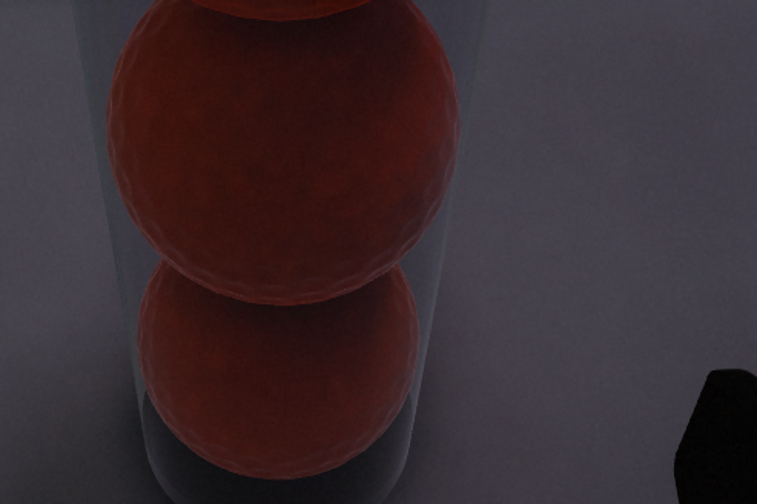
Operator: What distance lies between the point at (29, 76) and the tips of the gripper in inches? Reply in plain English.
Robot: Distance from the fingertips to the point at (29, 76): 7 inches.
Operator: I need the approach-axis distance from the fingertips to the clear plastic tube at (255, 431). In inches, please. Reply in plain English.
Robot: The approach-axis offset between the TCP and the clear plastic tube is 1 inch.
Operator: Given the gripper's current pointing direction, how far ahead of the fingertips is the point at (16, 300) in inches? Reply in plain English.
Robot: Projected onto the approach axis, the distance from the fingertips to the point at (16, 300) comes to 3 inches.
Operator: How far do I need to slide sideways to line up with the point at (16, 300) in inches? Reply in plain English.
Robot: The lateral move that lines the hand up with the point at (16, 300) is 2 inches left.
